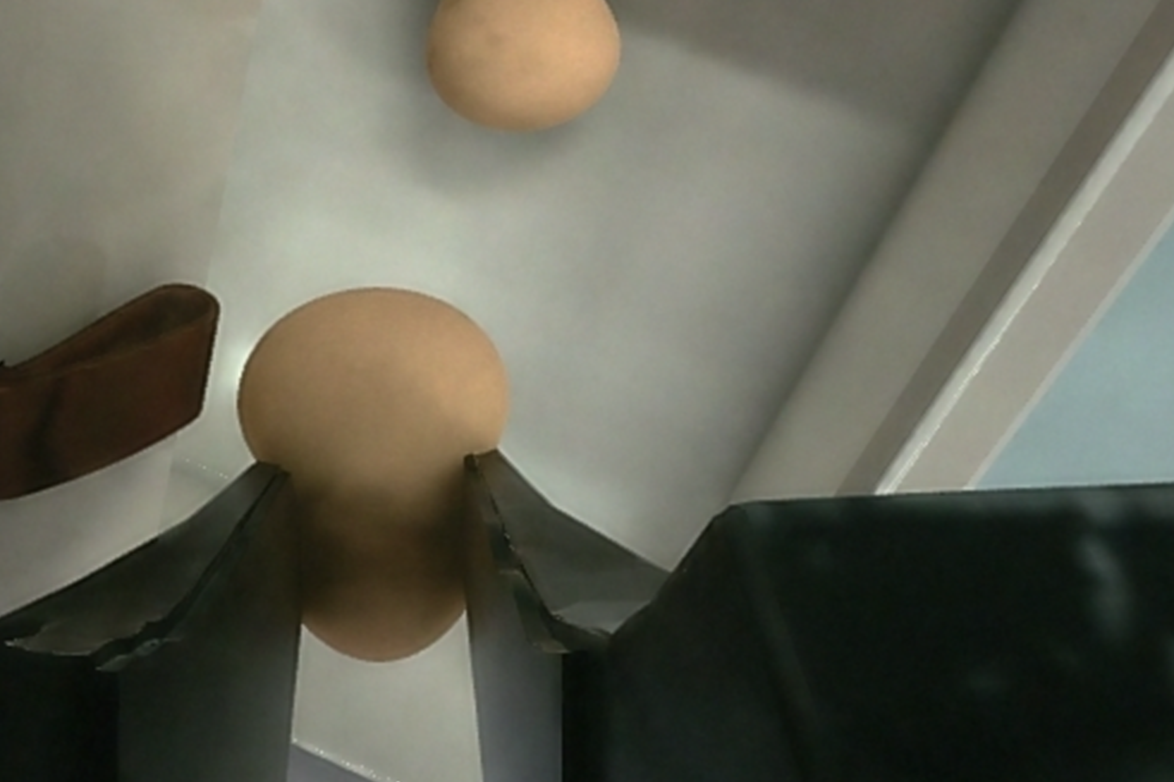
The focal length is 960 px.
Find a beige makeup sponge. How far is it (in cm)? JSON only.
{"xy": [376, 489], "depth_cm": 12.4}
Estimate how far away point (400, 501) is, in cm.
12.6
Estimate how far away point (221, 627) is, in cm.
8.4
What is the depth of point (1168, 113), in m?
0.128
